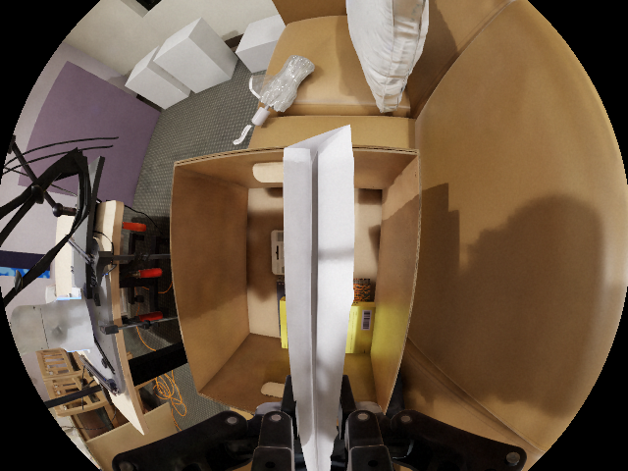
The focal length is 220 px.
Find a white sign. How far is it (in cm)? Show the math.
Location: (318, 273)
Edges: (285, 297), (354, 297)
Size in pixels = 354 - 285 = 69 px
Actual size: about 2.8 cm
Distance from the camera = focal length * actual size / size in pixels = 220 * 2.8 / 69 = 8.9 cm
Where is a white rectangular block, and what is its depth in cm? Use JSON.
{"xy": [196, 60], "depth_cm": 100.5}
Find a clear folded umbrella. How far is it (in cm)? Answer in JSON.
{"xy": [285, 92], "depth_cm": 50.9}
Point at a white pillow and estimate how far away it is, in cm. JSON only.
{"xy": [375, 28], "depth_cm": 26.8}
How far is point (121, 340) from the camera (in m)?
0.34
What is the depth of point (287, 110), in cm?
59.5
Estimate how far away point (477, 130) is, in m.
0.24
